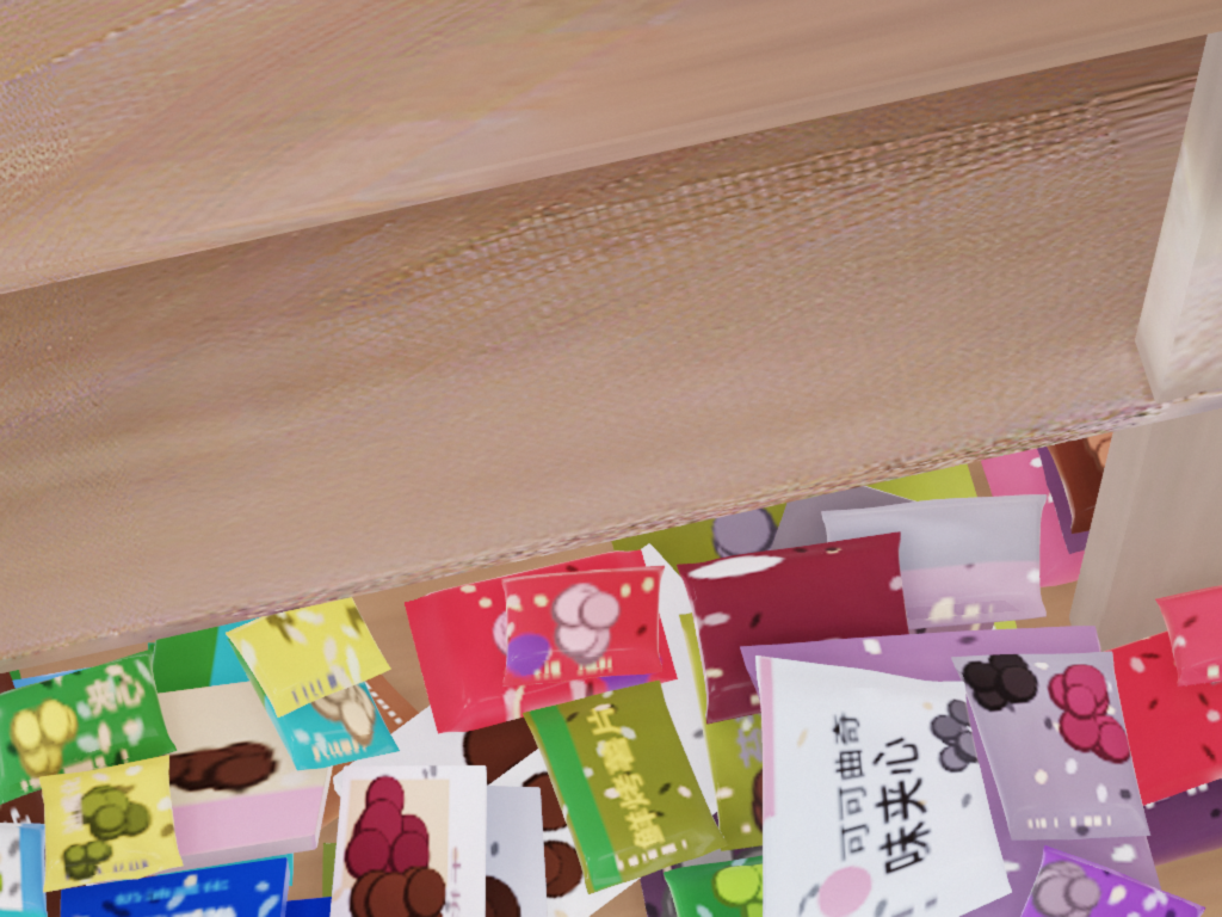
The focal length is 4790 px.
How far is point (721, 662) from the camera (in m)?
2.433
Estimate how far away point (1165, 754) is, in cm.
244.9
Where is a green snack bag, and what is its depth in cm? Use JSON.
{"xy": [613, 810], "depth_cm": 241.4}
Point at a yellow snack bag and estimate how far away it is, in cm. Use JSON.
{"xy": [273, 648], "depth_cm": 235.2}
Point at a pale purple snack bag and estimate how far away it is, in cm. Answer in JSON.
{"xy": [1072, 732], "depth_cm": 236.3}
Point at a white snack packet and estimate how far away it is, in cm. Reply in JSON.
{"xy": [843, 804], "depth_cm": 233.3}
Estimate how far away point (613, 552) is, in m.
2.488
